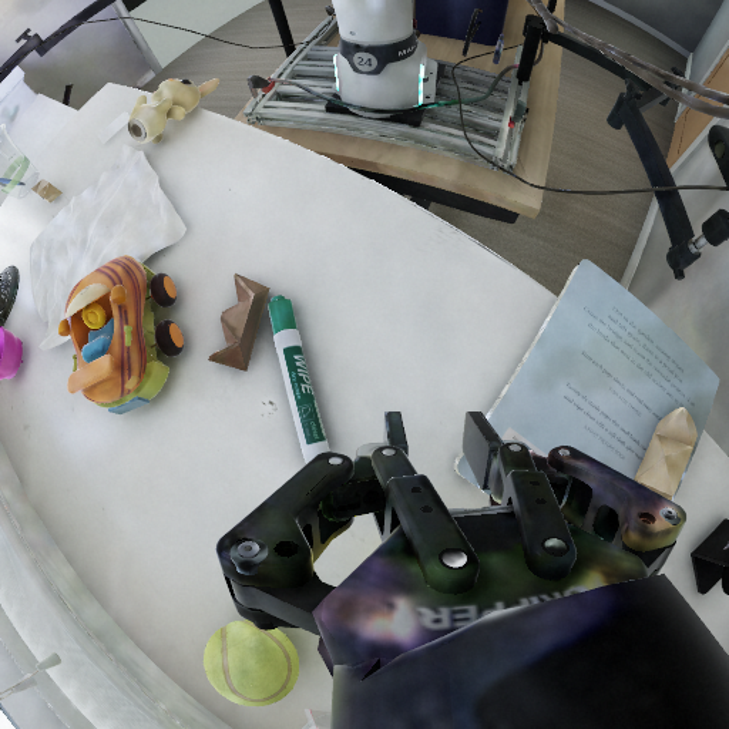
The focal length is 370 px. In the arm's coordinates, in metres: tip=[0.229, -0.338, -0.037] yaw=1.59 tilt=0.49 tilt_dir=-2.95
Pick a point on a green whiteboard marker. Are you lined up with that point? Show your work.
Green whiteboard marker: pixel (302, 395)
Spot straight below the gripper: (423, 432)
Gap right in the picture ≈ -0.076 m
Gap up in the picture ≈ 0.021 m
Picture right, in the arm's axes = (cos(yaw), sin(yaw)) = (cos(1.59), sin(1.59)) = (-0.019, 1.000)
Picture up, in the arm's axes = (-sin(yaw), cos(yaw)) = (-1.000, -0.019)
Move = gap right * picture right + gap up * picture up = -0.076 * (-0.019, 1.000) + 0.021 * (-1.000, -0.019) = (-0.020, -0.076) m
New position = tip + move = (0.229, -0.338) + (-0.020, -0.076) = (0.209, -0.414) m
Distance to move = sqrt((-0.020)^2 + (-0.076)^2) = 0.079 m
Lined up (within 0.02 m)? 0.079 >= 0.02, so no
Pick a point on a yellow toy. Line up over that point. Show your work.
Yellow toy: pixel (178, 91)
Spot straight below the gripper: (423, 432)
Gap right in the picture ≈ -0.243 m
Gap up in the picture ≈ 0.345 m
Picture right, in the arm's axes = (cos(yaw), sin(yaw)) = (cos(1.59), sin(1.59)) = (-0.019, 1.000)
Picture up, in the arm's axes = (-sin(yaw), cos(yaw)) = (-1.000, -0.019)
Move = gap right * picture right + gap up * picture up = -0.243 * (-0.019, 1.000) + 0.345 * (-1.000, -0.019) = (-0.340, -0.250) m
New position = tip + move = (0.229, -0.338) + (-0.340, -0.250) = (-0.111, -0.588) m
Distance to move = sqrt((-0.340)^2 + (-0.250)^2) = 0.422 m
Lined up before the move (within 0.02 m)? 0.422 >= 0.02, so no
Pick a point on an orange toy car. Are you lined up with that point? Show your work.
Orange toy car: pixel (121, 380)
Spot straight below the gripper: (423, 432)
Gap right in the picture ≈ -0.197 m
Gap up in the picture ≈ 0.025 m
Picture right, in the arm's axes = (cos(yaw), sin(yaw)) = (cos(1.59), sin(1.59)) = (-0.019, 1.000)
Picture up, in the arm's axes = (-sin(yaw), cos(yaw)) = (-1.000, -0.019)
Move = gap right * picture right + gap up * picture up = -0.197 * (-0.019, 1.000) + 0.025 * (-1.000, -0.019) = (-0.021, -0.197) m
New position = tip + move = (0.229, -0.338) + (-0.021, -0.197) = (0.208, -0.535) m
Distance to move = sqrt((-0.021)^2 + (-0.197)^2) = 0.198 m
Lined up (within 0.02 m)? 0.198 >= 0.02, so no
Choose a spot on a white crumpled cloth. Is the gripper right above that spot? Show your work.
White crumpled cloth: pixel (116, 211)
Spot straight below the gripper: (423, 432)
Gap right in the picture ≈ -0.293 m
Gap up in the picture ≈ 0.205 m
Picture right, in the arm's axes = (cos(yaw), sin(yaw)) = (cos(1.59), sin(1.59)) = (-0.019, 1.000)
Picture up, in the arm's axes = (-sin(yaw), cos(yaw)) = (-1.000, -0.019)
Move = gap right * picture right + gap up * picture up = -0.293 * (-0.019, 1.000) + 0.205 * (-1.000, -0.019) = (-0.199, -0.297) m
New position = tip + move = (0.229, -0.338) + (-0.199, -0.297) = (0.030, -0.635) m
Distance to move = sqrt((-0.199)^2 + (-0.297)^2) = 0.358 m
Lined up (within 0.02 m)? 0.358 >= 0.02, so no
